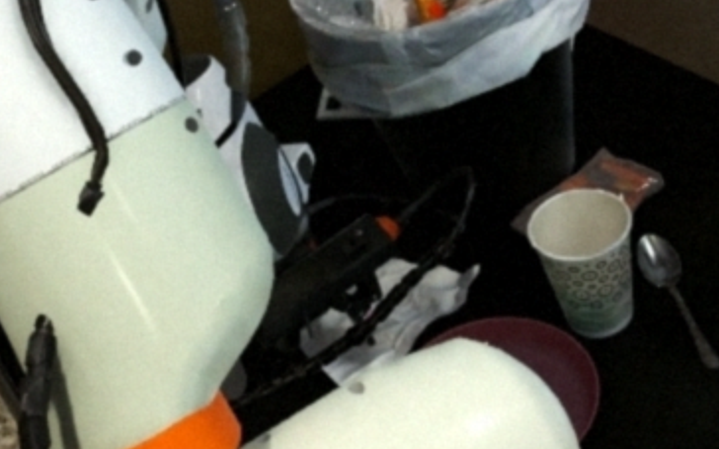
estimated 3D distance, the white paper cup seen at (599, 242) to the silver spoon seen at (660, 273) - 7.2 centimetres
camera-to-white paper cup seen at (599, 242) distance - 114.6 centimetres
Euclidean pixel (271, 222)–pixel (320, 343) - 34.9 centimetres
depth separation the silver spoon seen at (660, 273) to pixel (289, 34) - 40.6 centimetres
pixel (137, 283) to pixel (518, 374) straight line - 16.5 centimetres
